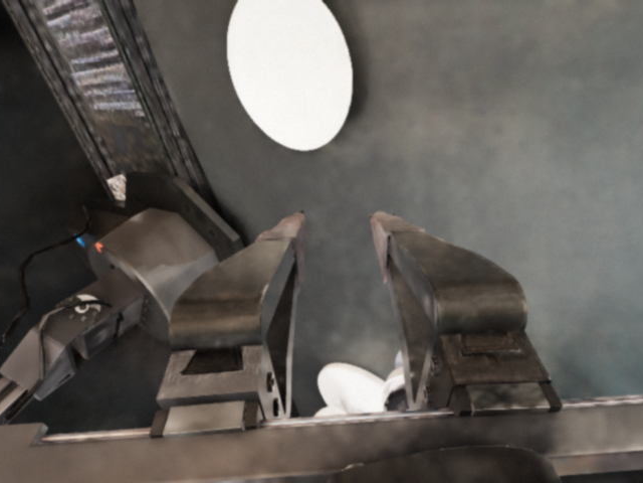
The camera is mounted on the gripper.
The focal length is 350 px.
Q: What is the distance between the camera and the white dish at (291,37) in centimetres?
A: around 22.2 cm
Q: What is the distance between the camera and the spot at (517,338) in centimetres?
A: around 7.3 cm
Q: What is the distance between the camera and the spot at (270,290) in centimetres?
A: around 8.6 cm
Q: What is the distance between the camera and the spot at (323,334) in centimetres?
A: around 39.4 cm
Q: What is the distance between the camera and the spot at (85,126) in centimetres?
A: around 43.6 cm
Q: What is the distance between the camera and the spot at (173,321) in centimetres?
A: around 7.6 cm
Q: What's the camera depth reading for the spot at (395,73) in centimetres?
A: around 20.1 cm
Q: What's the z-distance of the spot at (573,45) from the camera in centimetres?
A: around 14.9 cm
